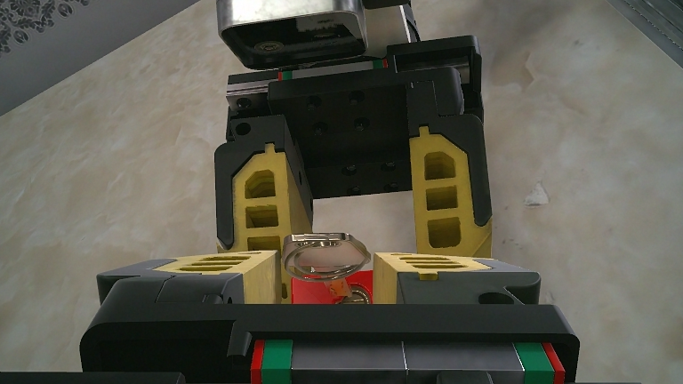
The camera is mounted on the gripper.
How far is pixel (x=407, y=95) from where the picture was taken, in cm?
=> Pixel (x=407, y=95) lies at roughly 25.4 cm from the camera.
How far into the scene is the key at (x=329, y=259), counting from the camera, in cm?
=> The distance from the camera to the key at (x=329, y=259) is 19.1 cm.
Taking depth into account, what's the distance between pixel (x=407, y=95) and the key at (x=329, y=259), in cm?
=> Measured point to point, pixel (x=407, y=95) and the key at (x=329, y=259) are 8.6 cm apart.
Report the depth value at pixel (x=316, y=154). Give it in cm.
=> In this image, the depth of pixel (x=316, y=154) is roughly 29.7 cm.
